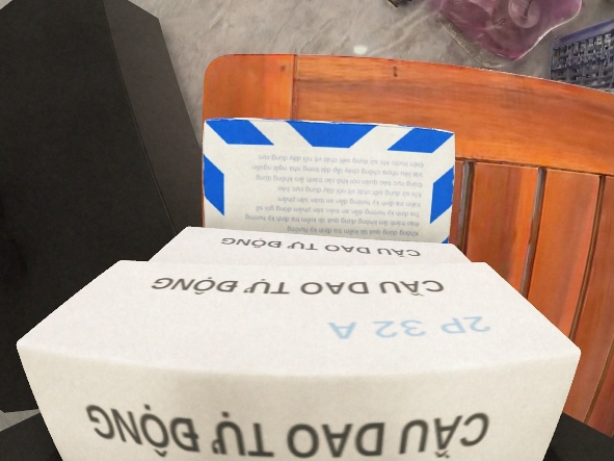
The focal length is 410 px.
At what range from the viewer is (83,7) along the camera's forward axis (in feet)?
1.343

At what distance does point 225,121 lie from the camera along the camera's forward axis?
0.117 m

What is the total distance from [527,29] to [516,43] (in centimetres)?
3.1

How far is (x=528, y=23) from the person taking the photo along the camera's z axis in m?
0.544

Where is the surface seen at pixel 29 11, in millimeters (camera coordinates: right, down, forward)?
(-389, -291, 410)

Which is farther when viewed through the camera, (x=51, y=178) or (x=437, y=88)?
(x=51, y=178)

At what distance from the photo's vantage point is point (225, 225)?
4.88 inches

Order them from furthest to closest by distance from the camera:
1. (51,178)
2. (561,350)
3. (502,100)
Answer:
(51,178) > (502,100) > (561,350)

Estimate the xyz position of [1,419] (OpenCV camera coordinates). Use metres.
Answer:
(-0.963, 0.593, 0.923)

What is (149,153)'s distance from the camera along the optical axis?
46.0cm

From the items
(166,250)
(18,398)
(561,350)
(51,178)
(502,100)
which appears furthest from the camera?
(18,398)

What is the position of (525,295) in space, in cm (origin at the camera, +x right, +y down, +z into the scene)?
(12.6, 3.9, 20.9)

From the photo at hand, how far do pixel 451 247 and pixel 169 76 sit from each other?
61.2cm

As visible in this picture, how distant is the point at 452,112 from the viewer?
18.5 centimetres

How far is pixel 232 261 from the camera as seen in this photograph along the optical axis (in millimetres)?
86

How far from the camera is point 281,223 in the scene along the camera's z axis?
0.404ft

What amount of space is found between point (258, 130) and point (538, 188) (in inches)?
6.40

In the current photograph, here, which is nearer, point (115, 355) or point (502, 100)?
point (115, 355)

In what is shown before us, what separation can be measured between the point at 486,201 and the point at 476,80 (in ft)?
0.206

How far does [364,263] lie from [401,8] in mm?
673

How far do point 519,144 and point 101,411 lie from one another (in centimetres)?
20.9

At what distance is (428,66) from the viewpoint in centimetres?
18.0

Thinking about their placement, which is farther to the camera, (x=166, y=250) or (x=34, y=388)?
(x=166, y=250)
